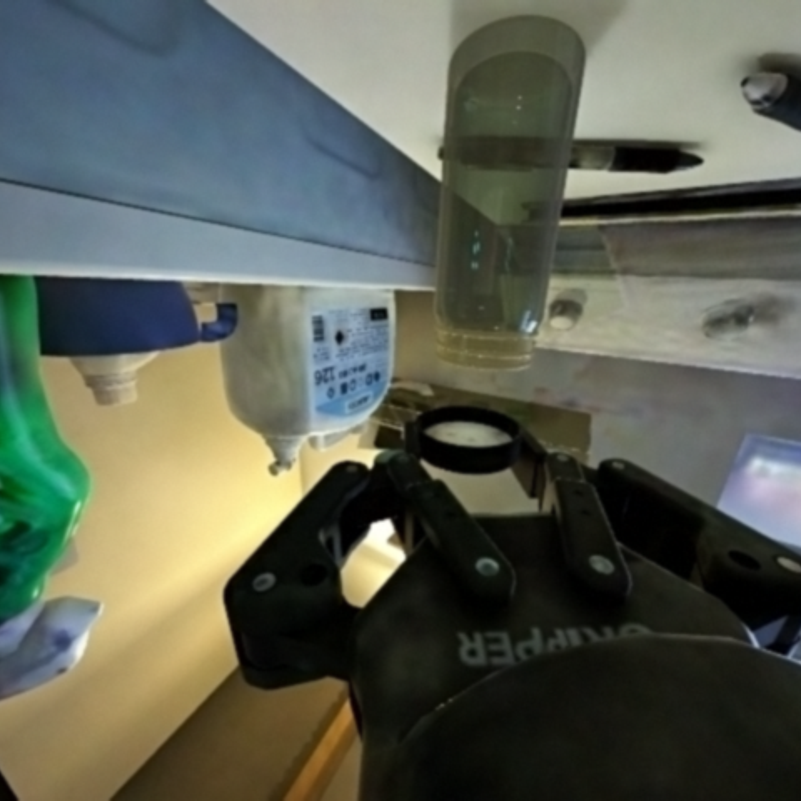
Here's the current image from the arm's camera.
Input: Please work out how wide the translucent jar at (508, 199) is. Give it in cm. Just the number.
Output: 4.5
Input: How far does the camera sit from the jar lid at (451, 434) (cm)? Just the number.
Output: 16.3
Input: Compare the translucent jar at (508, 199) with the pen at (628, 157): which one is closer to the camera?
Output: translucent jar
